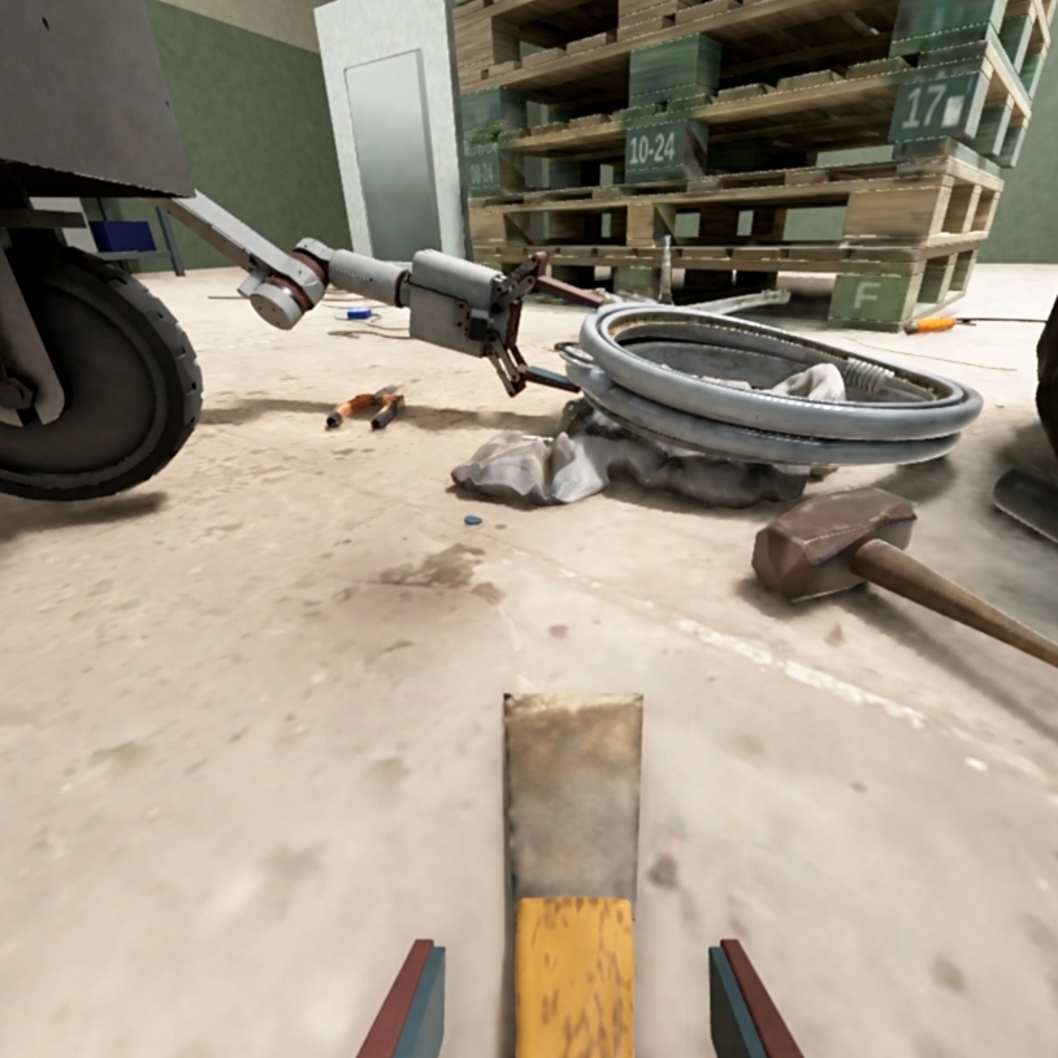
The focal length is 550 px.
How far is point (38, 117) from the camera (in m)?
0.215
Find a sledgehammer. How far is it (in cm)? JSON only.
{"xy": [853, 546], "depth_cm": 28.8}
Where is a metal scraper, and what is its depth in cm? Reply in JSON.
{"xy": [571, 1017], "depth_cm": 13.0}
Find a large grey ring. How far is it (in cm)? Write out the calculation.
Position in the image: (672, 402)
Opposite edges: (565, 347), (956, 445)
Apparent size = sqrt((956 - 565)**2 + (445 - 347)**2) = 403 px
True size ~ 30.2 cm
Distance = focal length * true size / apparent size = 550 * 30.2 / 403 = 41.2 cm
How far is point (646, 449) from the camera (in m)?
0.437
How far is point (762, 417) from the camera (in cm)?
36.9
